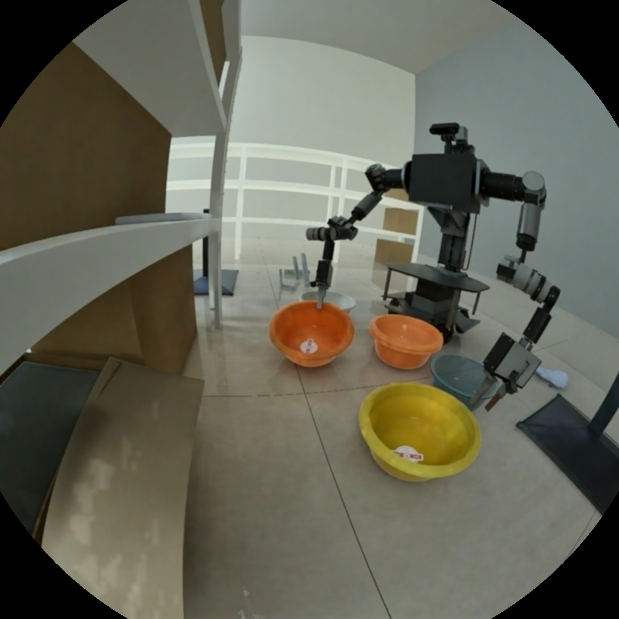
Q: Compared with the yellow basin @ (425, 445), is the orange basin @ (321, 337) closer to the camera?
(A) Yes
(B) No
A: B
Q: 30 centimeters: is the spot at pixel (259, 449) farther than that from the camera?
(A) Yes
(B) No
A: A
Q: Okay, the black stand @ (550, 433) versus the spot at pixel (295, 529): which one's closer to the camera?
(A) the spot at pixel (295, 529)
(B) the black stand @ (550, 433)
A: A
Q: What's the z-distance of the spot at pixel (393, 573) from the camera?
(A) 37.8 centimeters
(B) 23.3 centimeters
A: B
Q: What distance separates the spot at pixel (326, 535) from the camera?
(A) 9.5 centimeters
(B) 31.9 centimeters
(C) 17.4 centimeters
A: B
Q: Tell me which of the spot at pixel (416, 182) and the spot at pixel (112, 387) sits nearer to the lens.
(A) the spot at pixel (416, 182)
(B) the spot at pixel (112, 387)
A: B
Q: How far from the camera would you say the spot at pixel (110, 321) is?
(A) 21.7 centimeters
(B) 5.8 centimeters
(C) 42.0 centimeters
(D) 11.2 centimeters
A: C
